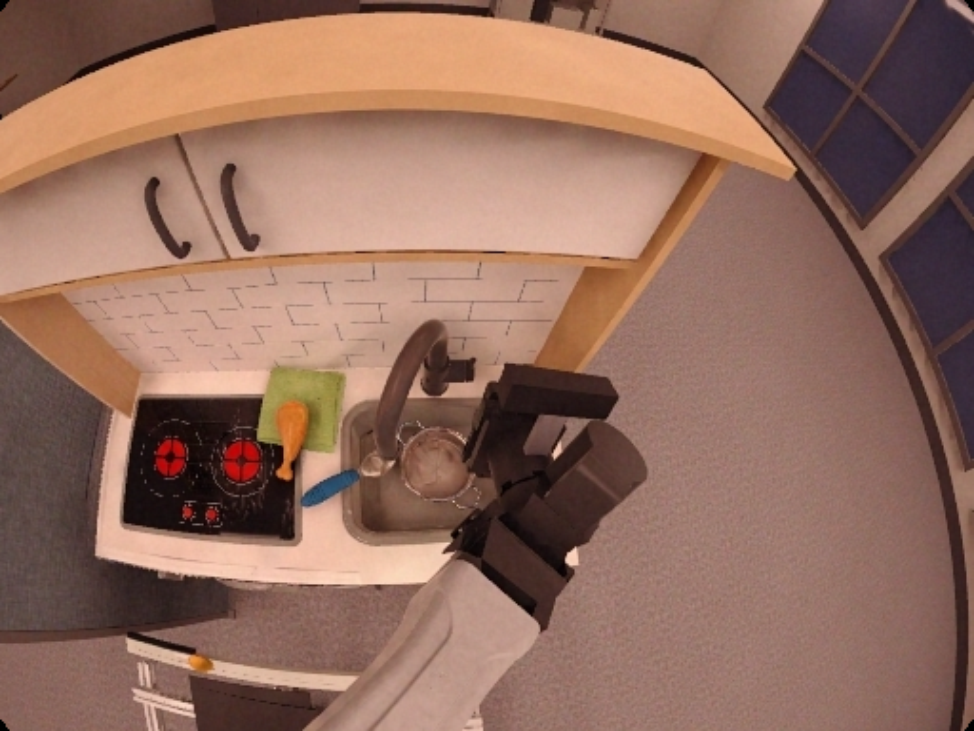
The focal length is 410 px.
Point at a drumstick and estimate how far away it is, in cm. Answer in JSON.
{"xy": [292, 414], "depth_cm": 44.9}
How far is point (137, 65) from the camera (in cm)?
13.0
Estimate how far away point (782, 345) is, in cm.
157.4
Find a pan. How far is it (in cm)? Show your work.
Location: (417, 461)
Opposite edges: (429, 500), (449, 428)
Apparent size = √((449 - 429)² + (500 - 428)²) = 75 px
True size ≈ 10.1 cm
Distance = focal length × true size / apparent size = 410 × 10.1 / 75 = 55.2 cm
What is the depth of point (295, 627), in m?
0.86
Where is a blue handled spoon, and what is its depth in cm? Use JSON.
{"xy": [316, 493], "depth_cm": 43.9}
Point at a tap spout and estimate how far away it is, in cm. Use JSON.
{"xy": [404, 368], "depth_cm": 33.9}
